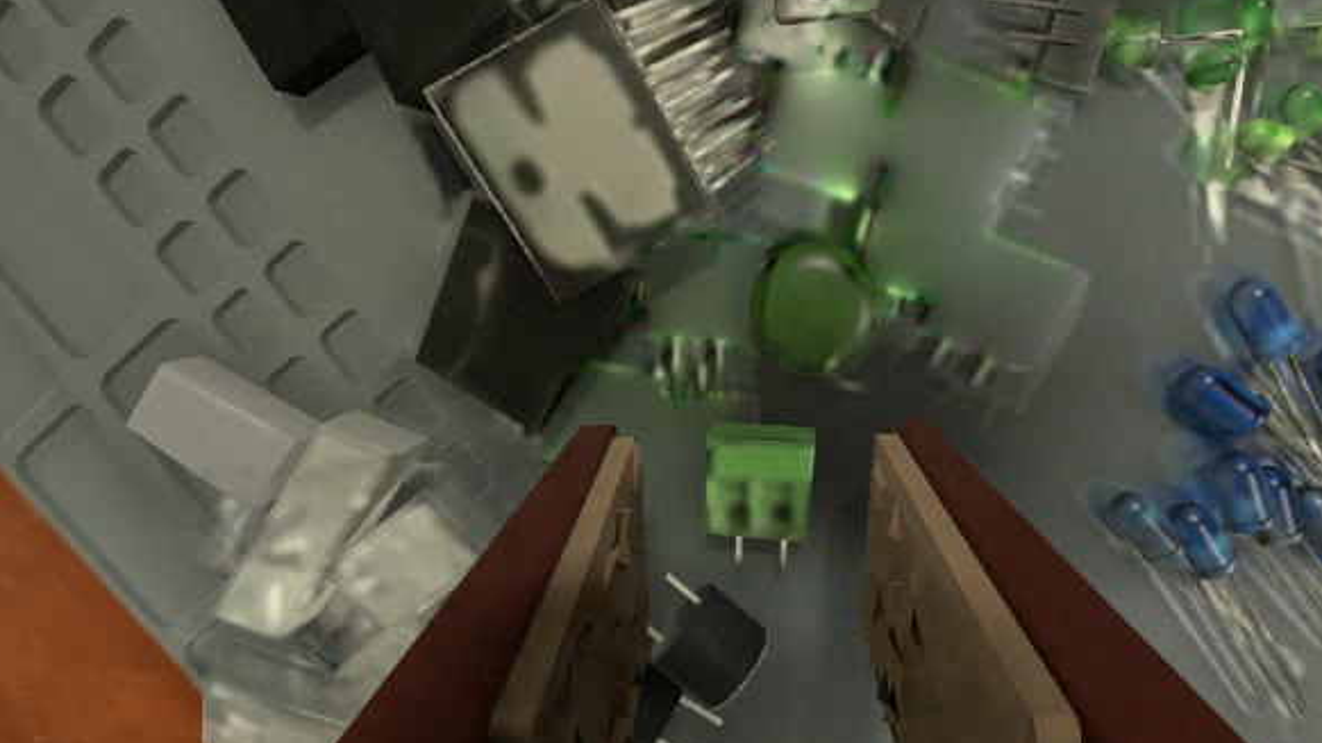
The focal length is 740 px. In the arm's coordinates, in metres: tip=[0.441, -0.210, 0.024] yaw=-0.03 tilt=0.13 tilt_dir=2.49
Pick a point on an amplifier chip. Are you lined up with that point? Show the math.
Amplifier chip: pixel (591, 178)
Where the gripper would land: (762, 498)
Error right in the picture: about -0.017 m
Error up in the picture: about 0.035 m
Picture right, in the arm's axes = (cos(yaw), sin(yaw)) = (cos(-0.03), sin(-0.03)) = (1.000, -0.030)
Picture up, in the arm's axes = (-sin(yaw), cos(yaw)) = (0.030, 1.000)
Move = error right * picture right + error up * picture up = -0.017 * (1.000, -0.030) + 0.035 * (0.030, 1.000) = (-0.016, 0.036) m
Target = tip + move = (0.441, -0.210) + (-0.016, 0.036) = (0.425, -0.174) m
Length of the move = sqrt((-0.016)^2 + 0.036^2) = 0.039 m
Lined up (within 0.02 m)? 0.039 >= 0.02, so no
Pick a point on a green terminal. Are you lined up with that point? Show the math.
Green terminal: pixel (750, 473)
Where the gripper would land: (762, 498)
Error right in the picture: about -0.001 m
Error up in the picture: about 0.003 m
Picture right, in the arm's axes = (cos(yaw), sin(yaw)) = (cos(-0.03), sin(-0.03)) = (1.000, -0.030)
Picture up, in the arm's axes = (-sin(yaw), cos(yaw)) = (0.030, 1.000)
Move = error right * picture right + error up * picture up = -0.001 * (1.000, -0.030) + 0.003 * (0.030, 1.000) = (-0.001, 0.003) m
Target = tip + move = (0.441, -0.210) + (-0.001, 0.003) = (0.440, -0.207) m
Length of the move = sqrt((-0.001)^2 + 0.003^2) = 0.003 m
Lined up (within 0.02 m)? 0.003 < 0.02, so yes
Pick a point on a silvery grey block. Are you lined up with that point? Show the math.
Silvery grey block: pixel (310, 530)
Where the gripper would land: (762, 498)
Error right in the picture: about -0.055 m
Error up in the picture: about -0.006 m
Picture right, in the arm's axes = (cos(yaw), sin(yaw)) = (cos(-0.03), sin(-0.03)) = (1.000, -0.030)
Picture up, in the arm's axes = (-sin(yaw), cos(yaw)) = (0.030, 1.000)
Move = error right * picture right + error up * picture up = -0.055 * (1.000, -0.030) + (-0.006) * (0.030, 1.000) = (-0.055, -0.004) m
Target = tip + move = (0.441, -0.210) + (-0.055, -0.004) = (0.386, -0.214) m
Length of the move = sqrt((-0.055)^2 + (-0.004)^2) = 0.055 m
Lined up (within 0.02 m)? 0.055 >= 0.02, so no
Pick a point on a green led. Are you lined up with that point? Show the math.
Green led: pixel (1304, 105)
Where the gripper would land: (762, 498)
Error right in the picture: about 0.052 m
Error up in the picture: about 0.041 m
Picture right, in the arm's axes = (cos(yaw), sin(yaw)) = (cos(-0.03), sin(-0.03)) = (1.000, -0.030)
Picture up, in the arm's axes = (-sin(yaw), cos(yaw)) = (0.030, 1.000)
Move = error right * picture right + error up * picture up = 0.052 * (1.000, -0.030) + 0.041 * (0.030, 1.000) = (0.053, 0.039) m
Target = tip + move = (0.441, -0.210) + (0.053, 0.039) = (0.494, -0.171) m
Length of the move = sqrt(0.053^2 + 0.039^2) = 0.066 m
Lined up (within 0.02 m)? 0.066 >= 0.02, so no
